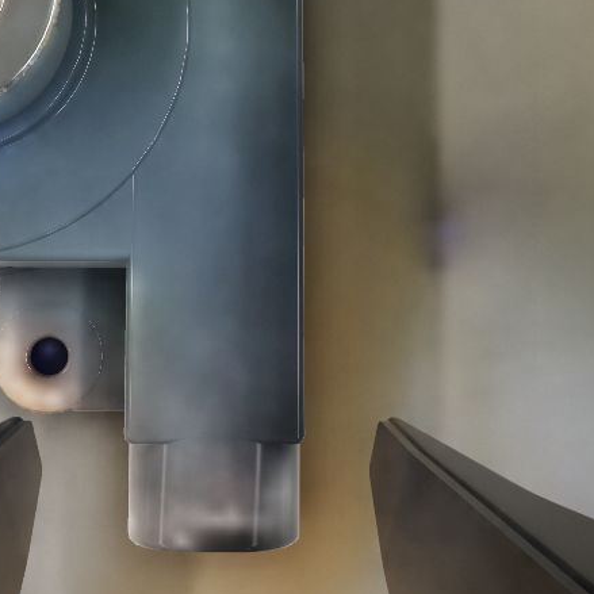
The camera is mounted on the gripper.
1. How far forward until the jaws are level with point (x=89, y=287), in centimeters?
3.0 centimeters.
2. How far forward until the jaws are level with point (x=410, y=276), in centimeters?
3.9 centimeters.
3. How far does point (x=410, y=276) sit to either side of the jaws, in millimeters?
Right by 34 millimeters.
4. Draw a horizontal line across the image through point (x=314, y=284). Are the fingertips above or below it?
Below.
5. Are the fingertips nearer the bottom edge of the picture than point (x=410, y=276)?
Yes.
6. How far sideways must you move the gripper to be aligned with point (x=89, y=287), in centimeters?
Left by 1.9 centimeters.
